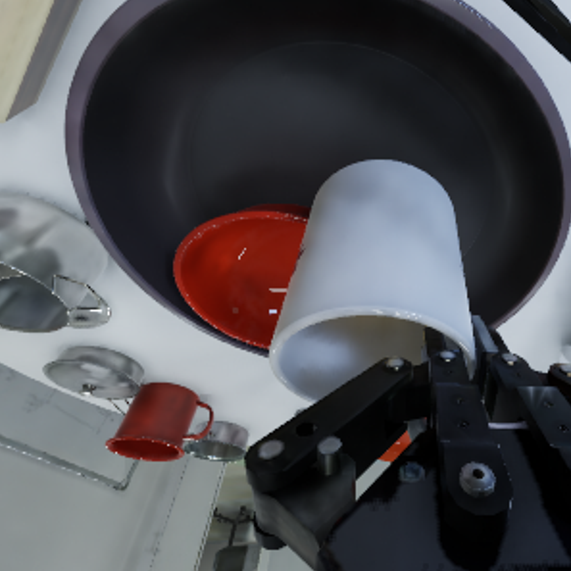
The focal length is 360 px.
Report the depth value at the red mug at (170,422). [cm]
55 centimetres
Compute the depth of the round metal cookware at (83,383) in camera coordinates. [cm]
53 centimetres
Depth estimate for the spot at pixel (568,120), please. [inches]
8 inches
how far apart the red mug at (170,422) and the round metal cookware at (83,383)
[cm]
11 centimetres
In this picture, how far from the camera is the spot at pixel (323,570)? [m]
0.06 metres
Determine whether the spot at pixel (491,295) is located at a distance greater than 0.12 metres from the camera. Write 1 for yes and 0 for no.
1
